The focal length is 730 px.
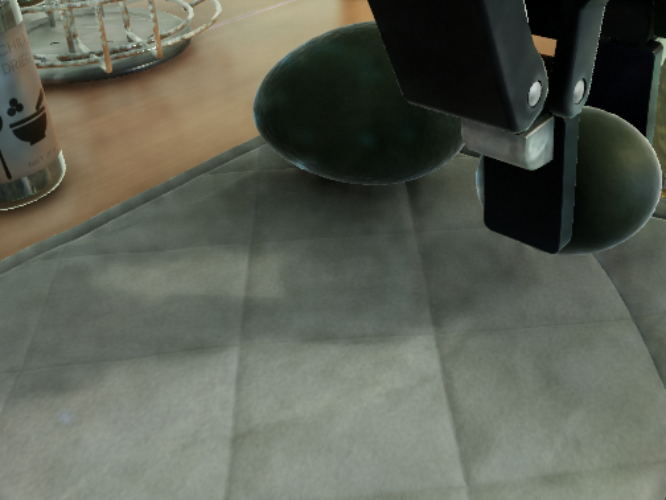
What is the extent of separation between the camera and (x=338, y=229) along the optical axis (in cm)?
25.0

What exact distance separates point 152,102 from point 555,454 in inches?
10.92

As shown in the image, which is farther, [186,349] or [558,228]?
[186,349]

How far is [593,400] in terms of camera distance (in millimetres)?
177

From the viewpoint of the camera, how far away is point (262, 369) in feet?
0.649

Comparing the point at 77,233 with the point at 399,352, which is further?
the point at 77,233

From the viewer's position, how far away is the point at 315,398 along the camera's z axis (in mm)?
187

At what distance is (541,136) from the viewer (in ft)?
0.499

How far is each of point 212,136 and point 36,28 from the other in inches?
7.58

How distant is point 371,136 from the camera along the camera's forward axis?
23.6cm

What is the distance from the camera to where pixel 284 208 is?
0.867 ft

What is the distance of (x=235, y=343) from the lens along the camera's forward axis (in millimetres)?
209

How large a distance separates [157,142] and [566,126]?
0.223 metres

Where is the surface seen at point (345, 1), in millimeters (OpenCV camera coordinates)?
(9, -175, 500)

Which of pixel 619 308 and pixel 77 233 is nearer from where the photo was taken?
pixel 619 308

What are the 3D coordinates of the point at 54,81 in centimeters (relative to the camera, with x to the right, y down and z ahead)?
(-14.7, -9.1, 39.6)
